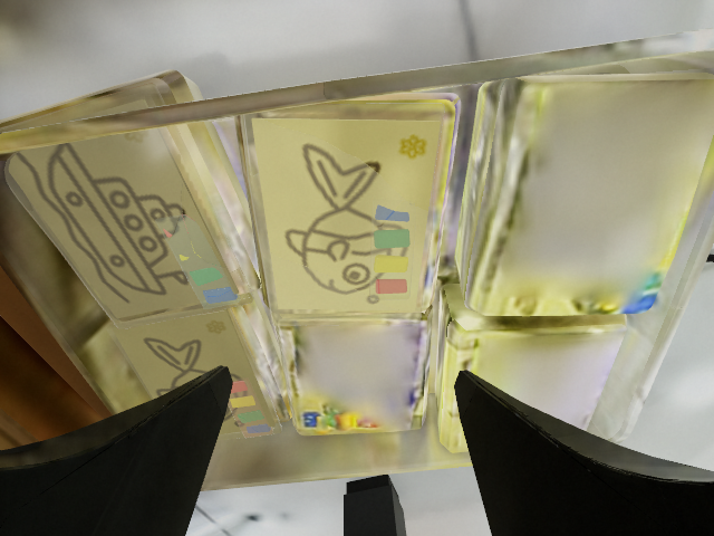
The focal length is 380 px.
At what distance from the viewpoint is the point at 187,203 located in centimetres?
19.9

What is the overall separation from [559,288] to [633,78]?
105mm

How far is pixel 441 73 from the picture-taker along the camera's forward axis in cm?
14.8

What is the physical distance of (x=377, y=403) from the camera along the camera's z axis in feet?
0.957

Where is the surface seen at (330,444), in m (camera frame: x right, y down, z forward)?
(-0.021, 0.144, 0.308)

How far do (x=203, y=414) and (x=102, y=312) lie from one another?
0.168 meters

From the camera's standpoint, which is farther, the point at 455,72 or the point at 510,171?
the point at 510,171

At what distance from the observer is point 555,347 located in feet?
0.770

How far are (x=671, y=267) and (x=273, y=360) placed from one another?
253 mm

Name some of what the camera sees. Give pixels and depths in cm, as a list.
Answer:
- ship card (117, 210): 19.9 cm

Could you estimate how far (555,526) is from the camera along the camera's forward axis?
80 millimetres

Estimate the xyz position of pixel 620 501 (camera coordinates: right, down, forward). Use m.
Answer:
(0.043, 0.038, 0.062)

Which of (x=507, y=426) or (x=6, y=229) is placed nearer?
(x=507, y=426)

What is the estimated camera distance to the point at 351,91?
15.1cm

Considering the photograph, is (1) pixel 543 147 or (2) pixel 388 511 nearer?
(1) pixel 543 147

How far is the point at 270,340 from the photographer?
10.76 inches

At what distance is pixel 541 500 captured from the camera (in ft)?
0.281

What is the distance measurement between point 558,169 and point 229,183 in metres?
0.167
